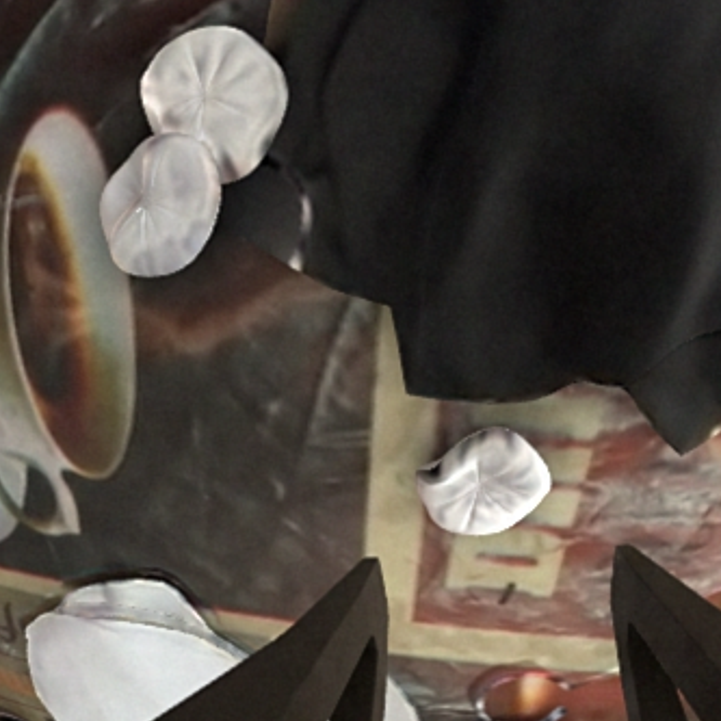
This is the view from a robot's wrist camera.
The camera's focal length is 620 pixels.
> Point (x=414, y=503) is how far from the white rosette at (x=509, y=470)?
2.8 centimeters
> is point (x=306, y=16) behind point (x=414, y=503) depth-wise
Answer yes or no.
No
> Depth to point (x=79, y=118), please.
12.3 centimeters
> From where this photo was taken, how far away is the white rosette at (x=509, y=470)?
13.0 centimeters
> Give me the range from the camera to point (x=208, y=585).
16.7 centimeters
